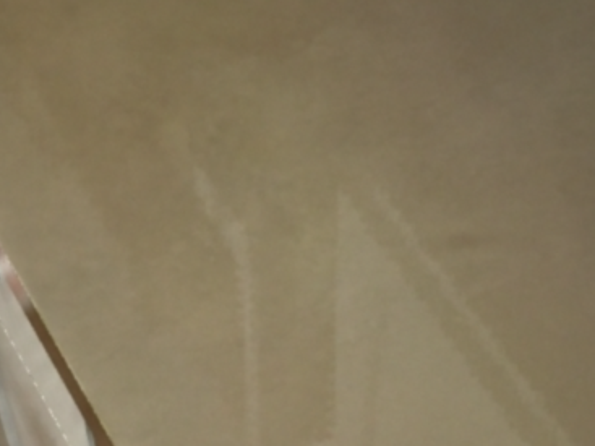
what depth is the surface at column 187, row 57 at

76.0 cm

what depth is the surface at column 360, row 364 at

66.3 cm

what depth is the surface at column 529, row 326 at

67.4 cm

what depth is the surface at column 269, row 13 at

77.6 cm

